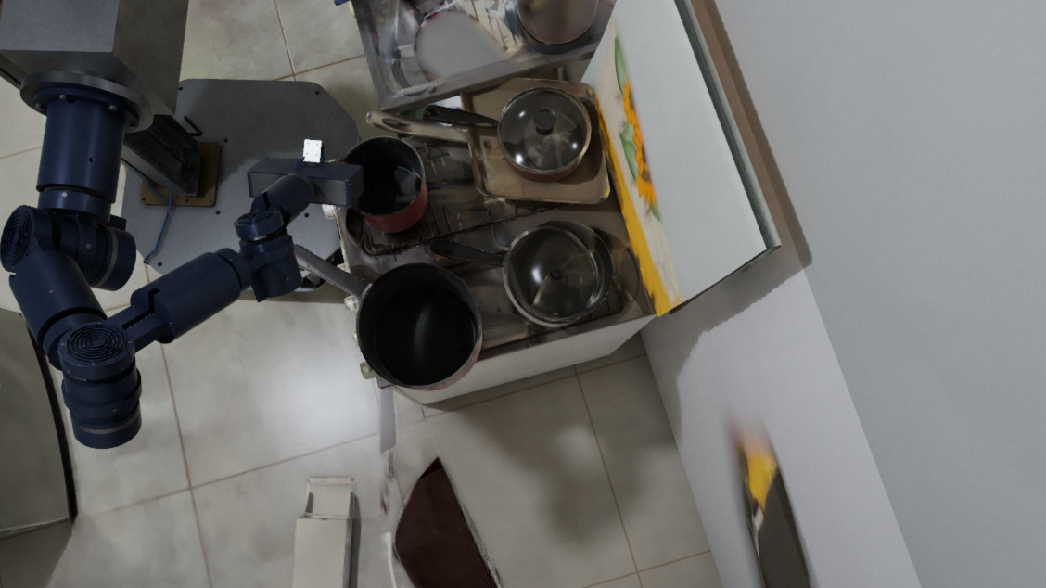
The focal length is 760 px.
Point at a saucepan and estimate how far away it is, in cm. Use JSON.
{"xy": [475, 122], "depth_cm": 141.6}
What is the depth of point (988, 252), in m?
0.707
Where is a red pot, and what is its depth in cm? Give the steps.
Pixel: (404, 344)
Endpoints: (376, 372), (391, 268)
Size in pixels = sqrt((391 - 376)**2 + (372 - 268)**2) = 105 px
Real size ~ 17.8 cm
Distance from the camera = focal length * real size / size in pixels = 760 * 17.8 / 105 = 128.8 cm
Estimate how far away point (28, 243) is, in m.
1.012
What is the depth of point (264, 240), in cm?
101.8
